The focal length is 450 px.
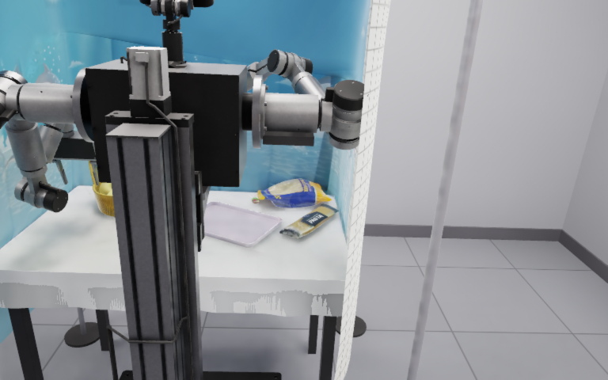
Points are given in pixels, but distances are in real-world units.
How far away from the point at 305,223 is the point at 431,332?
1.108 meters

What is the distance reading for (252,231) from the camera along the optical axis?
57.48 inches

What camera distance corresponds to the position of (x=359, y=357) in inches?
78.71

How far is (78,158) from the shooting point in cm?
136.0

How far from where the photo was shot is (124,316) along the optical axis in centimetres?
218.8

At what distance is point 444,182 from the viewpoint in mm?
884

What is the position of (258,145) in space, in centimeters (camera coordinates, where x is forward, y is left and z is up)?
(95.0, 9.6, 9.4)

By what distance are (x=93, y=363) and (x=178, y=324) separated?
4.218 feet

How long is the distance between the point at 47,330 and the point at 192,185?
1710 millimetres

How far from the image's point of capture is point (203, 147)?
906 mm

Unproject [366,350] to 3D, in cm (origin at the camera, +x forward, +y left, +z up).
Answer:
(204.4, -28.5, -72.6)

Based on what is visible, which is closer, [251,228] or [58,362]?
[251,228]

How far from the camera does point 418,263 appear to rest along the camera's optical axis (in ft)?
9.156

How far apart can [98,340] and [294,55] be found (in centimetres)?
159.5

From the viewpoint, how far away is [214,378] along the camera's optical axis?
1411 mm

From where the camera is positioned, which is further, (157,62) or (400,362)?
(400,362)

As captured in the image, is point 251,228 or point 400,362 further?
point 400,362
